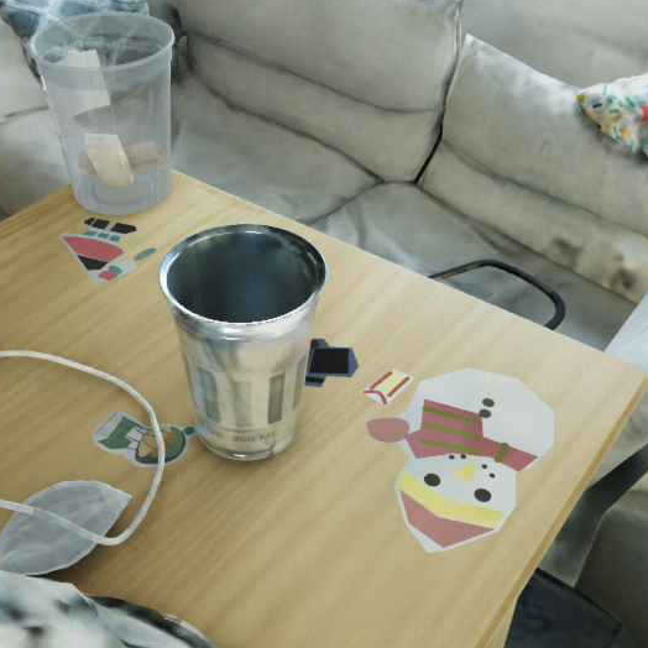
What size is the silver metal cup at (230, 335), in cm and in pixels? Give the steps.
Actual span ~ 13.9 cm
Edge pixels: (209, 448), (252, 224)
Apparent span = sqrt((252 - 209)**2 + (448 - 224)**2) = 228 px
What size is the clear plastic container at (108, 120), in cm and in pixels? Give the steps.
Actual span ~ 16.8 cm
Edge pixels: (101, 12), (101, 213)
Apparent span = 213 - 12 = 201 px
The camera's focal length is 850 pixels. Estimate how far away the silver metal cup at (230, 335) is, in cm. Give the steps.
Distance = focal length * actual span / apparent span = 850 * 13.9 / 228 = 51.8 cm
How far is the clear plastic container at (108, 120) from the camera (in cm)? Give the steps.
Distance = focal length * actual span / apparent span = 850 * 16.8 / 201 = 71.0 cm
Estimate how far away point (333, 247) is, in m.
0.69
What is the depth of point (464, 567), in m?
0.46
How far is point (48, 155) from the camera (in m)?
2.03
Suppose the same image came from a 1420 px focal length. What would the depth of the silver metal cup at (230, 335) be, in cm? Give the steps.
Distance = focal length * actual span / apparent span = 1420 * 13.9 / 228 = 86.6 cm
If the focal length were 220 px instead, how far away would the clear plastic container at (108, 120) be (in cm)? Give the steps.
Distance = focal length * actual span / apparent span = 220 * 16.8 / 201 = 18.4 cm
